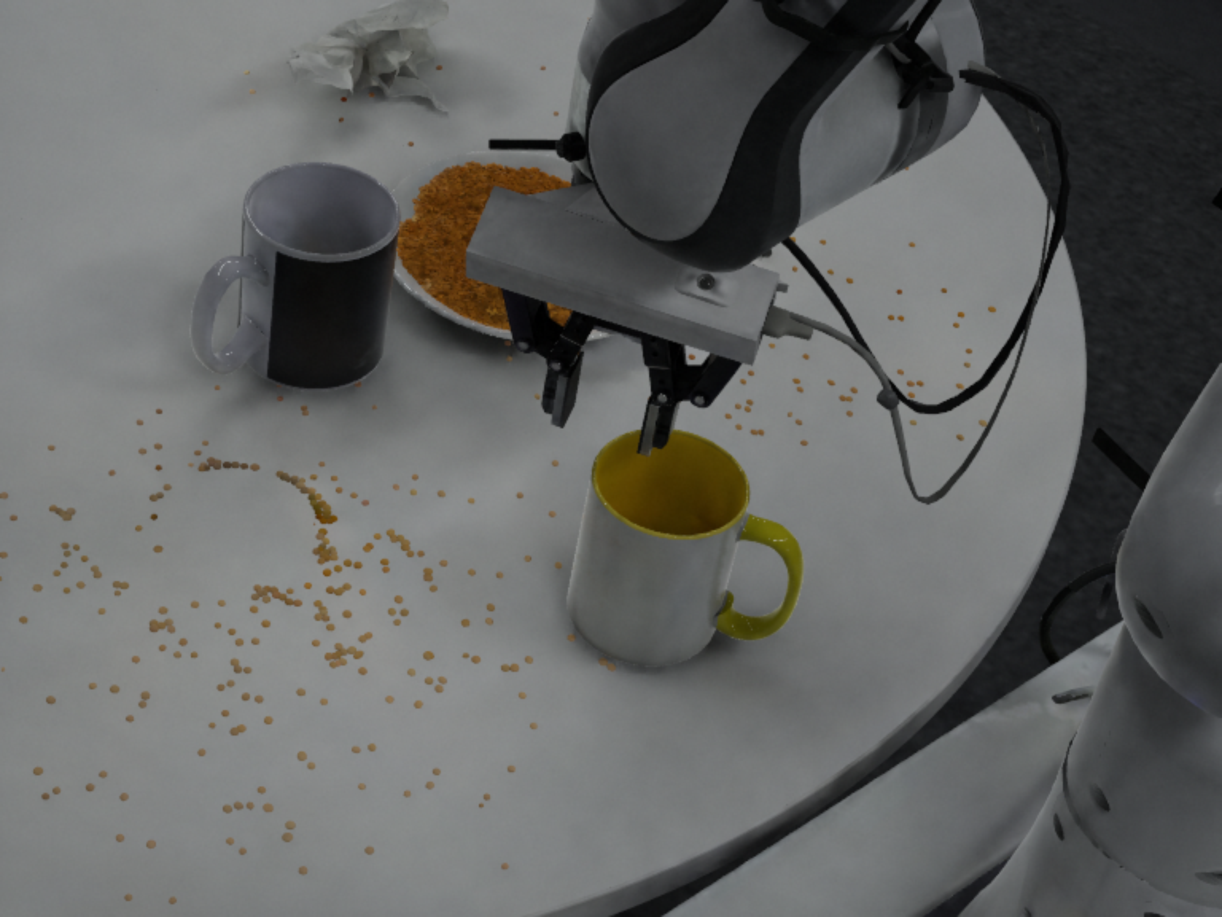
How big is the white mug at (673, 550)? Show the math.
True size ≈ 11.7 cm
Edges: (579, 532), (803, 575)
Size in the image = √((803 - 579)² + (575 - 532)²) = 228 px
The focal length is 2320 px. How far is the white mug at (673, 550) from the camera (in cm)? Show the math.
Distance from the camera = focal length × true size / size in the image = 2320 × 11.7 / 228 = 119.1 cm
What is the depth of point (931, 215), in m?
1.56
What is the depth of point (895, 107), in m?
0.91
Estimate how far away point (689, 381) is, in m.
1.14
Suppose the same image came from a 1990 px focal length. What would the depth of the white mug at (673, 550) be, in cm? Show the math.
Distance from the camera = focal length × true size / size in the image = 1990 × 11.7 / 228 = 102.1 cm
